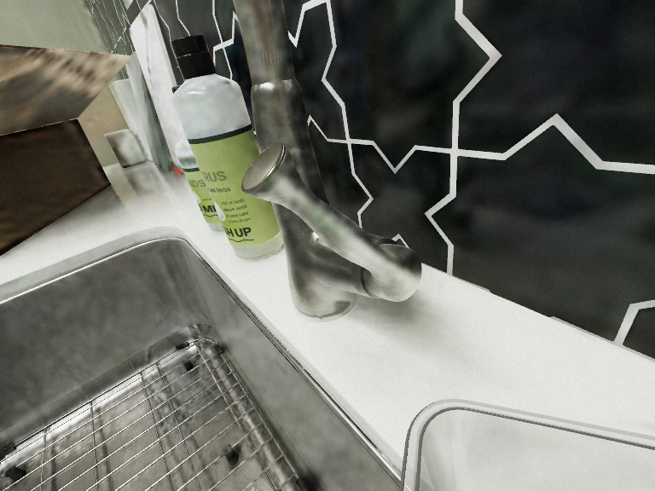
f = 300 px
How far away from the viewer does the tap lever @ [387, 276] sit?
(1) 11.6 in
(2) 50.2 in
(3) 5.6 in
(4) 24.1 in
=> 3
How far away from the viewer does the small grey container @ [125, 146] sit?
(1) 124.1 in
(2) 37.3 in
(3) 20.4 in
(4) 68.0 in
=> 2
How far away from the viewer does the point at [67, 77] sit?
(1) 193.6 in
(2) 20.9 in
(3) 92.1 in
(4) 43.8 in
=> 2
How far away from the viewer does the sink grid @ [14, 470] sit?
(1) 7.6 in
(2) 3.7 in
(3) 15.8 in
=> 3
